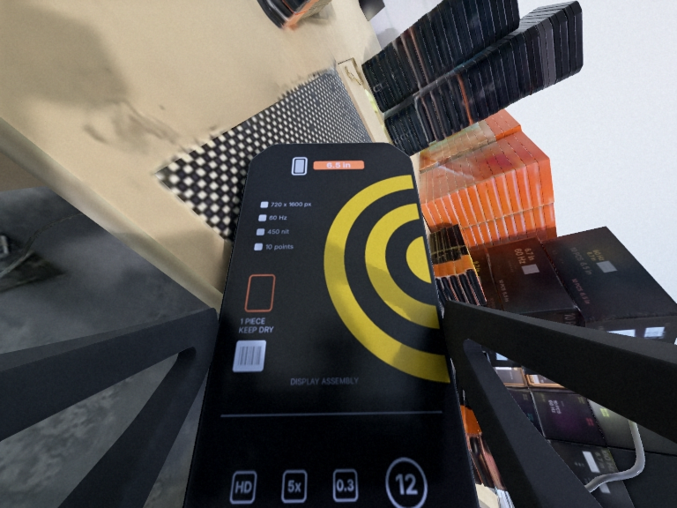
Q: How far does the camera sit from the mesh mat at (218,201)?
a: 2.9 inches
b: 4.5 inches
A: b: 4.5 inches
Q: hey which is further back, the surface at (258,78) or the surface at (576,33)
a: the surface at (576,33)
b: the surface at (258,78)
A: a: the surface at (576,33)
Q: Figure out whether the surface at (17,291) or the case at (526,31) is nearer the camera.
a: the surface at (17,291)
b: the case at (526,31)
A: b: the case at (526,31)
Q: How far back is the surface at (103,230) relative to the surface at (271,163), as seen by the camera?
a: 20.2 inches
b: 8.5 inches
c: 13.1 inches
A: a: 20.2 inches
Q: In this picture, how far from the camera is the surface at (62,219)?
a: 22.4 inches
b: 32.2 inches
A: a: 22.4 inches
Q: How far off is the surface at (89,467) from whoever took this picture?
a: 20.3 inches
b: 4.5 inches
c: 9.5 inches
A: a: 20.3 inches
